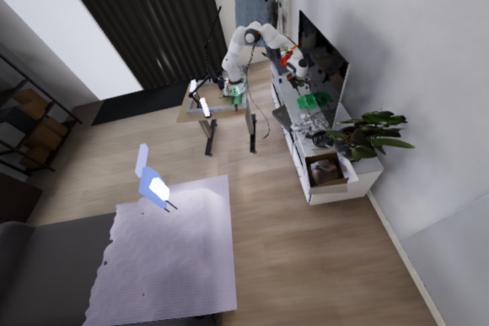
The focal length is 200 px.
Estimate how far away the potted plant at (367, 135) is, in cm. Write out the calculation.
Real span ~ 25.0 cm
Edge pixels: (362, 114), (373, 157)
Span in pixels = sqrt((373 - 362)**2 + (157 - 114)**2) = 44 px
Distance = focal length * real span / span in pixels = 200 * 25.0 / 44 = 113.6 cm
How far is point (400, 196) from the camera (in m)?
1.393
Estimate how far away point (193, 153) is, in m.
2.584
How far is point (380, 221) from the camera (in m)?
1.691
